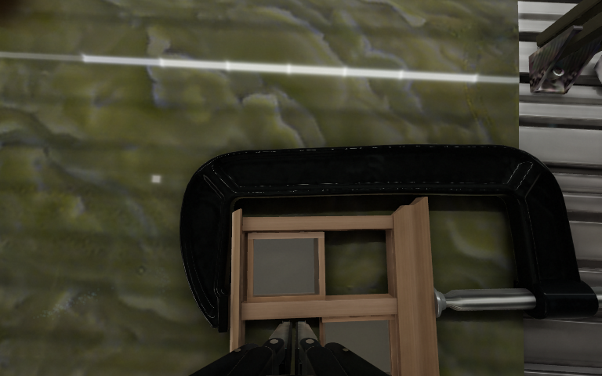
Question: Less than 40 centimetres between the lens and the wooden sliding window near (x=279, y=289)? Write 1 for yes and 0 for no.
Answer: 1

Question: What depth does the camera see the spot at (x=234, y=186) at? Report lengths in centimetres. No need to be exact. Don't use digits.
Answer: twenty centimetres

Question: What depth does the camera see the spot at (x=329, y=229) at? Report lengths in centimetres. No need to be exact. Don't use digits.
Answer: nineteen centimetres

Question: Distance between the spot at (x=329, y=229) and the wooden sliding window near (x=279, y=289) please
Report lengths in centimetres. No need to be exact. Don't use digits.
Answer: six centimetres

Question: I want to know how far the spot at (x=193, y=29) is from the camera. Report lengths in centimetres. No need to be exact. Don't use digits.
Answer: twenty-three centimetres

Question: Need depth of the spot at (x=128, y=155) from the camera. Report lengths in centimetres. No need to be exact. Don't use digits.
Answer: twenty-two centimetres

